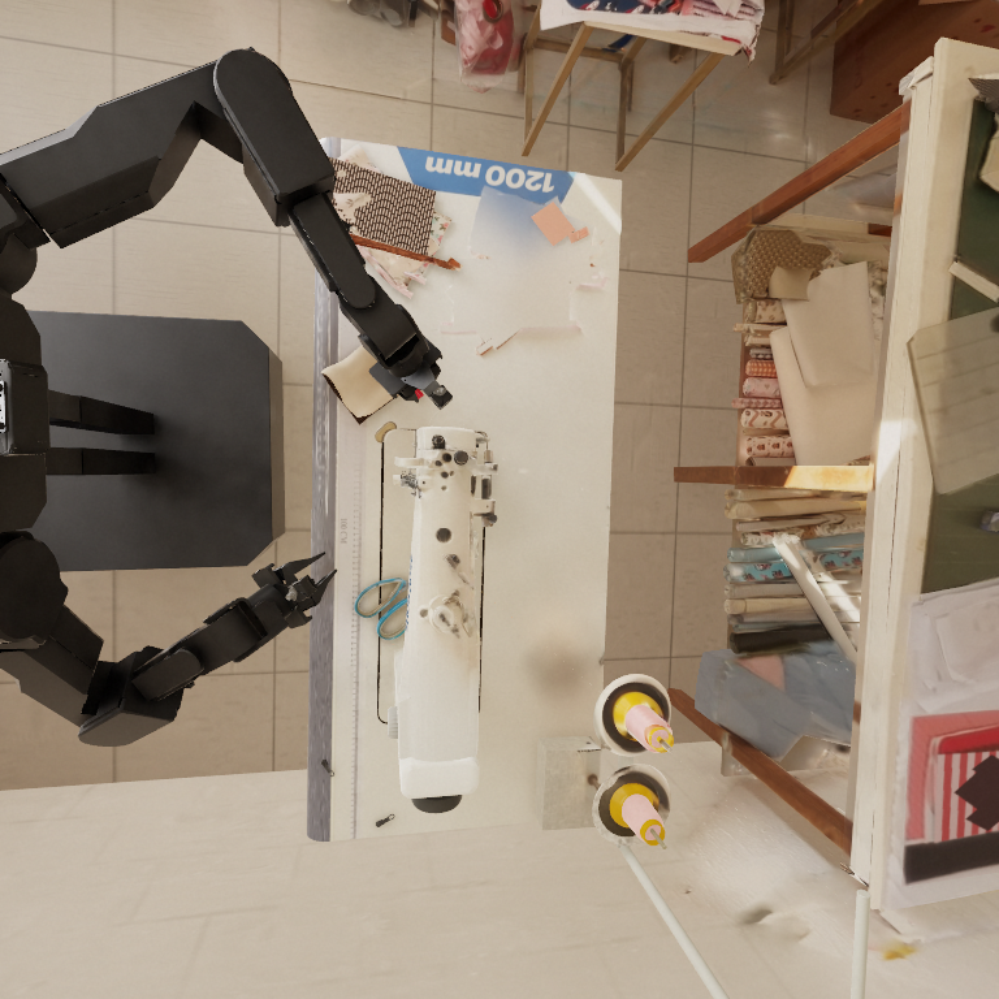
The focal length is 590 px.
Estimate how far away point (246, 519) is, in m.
1.455
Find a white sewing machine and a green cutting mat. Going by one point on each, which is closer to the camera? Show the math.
White sewing machine: at (446, 736), depth ≈ 83.2 cm
Green cutting mat: at (955, 557), depth ≈ 110.3 cm
Compare the depths: 83.2 < 110.3
Closer: white sewing machine
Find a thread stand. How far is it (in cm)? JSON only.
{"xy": [653, 692], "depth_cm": 92.5}
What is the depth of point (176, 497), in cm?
142.0
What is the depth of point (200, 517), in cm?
143.4
